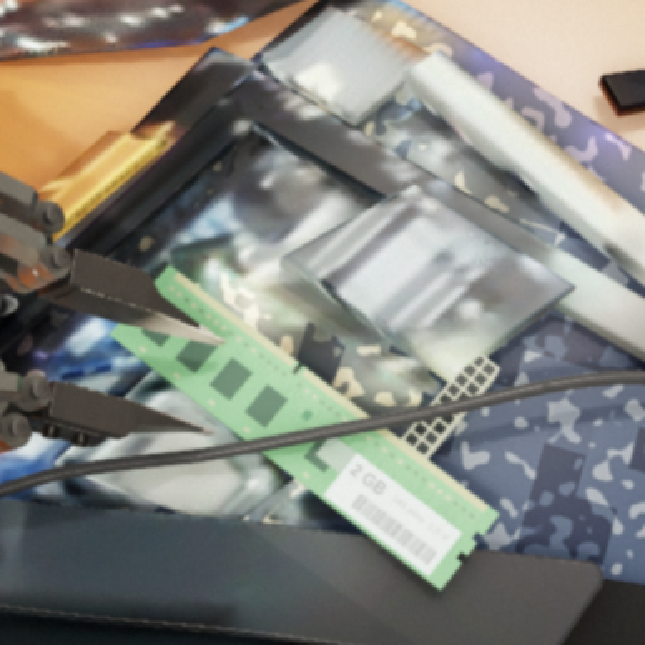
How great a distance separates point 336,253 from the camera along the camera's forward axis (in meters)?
0.641

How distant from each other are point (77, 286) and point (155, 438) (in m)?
0.066

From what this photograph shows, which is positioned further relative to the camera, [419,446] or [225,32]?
[225,32]

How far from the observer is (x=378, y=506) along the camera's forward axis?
0.616 m

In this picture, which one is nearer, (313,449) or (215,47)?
(313,449)

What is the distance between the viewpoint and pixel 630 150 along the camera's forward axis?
67.2 cm

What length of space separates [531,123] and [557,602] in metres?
0.164

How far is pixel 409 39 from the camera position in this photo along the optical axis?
678 mm

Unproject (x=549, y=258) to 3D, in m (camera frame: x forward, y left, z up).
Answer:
(0.651, -0.074, 0.021)

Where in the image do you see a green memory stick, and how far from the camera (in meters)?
(386, 507), 0.616 meters

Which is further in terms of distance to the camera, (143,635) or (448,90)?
(448,90)

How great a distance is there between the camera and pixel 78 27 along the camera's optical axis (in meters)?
0.669

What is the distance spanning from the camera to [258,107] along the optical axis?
2.168 feet

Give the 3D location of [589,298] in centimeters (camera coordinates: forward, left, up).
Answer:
(64.7, -8.7, 0.8)

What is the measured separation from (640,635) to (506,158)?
6.31 inches

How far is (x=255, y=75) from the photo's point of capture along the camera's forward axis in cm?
66.4

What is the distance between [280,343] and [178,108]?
87mm

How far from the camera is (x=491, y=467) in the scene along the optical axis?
0.638 metres
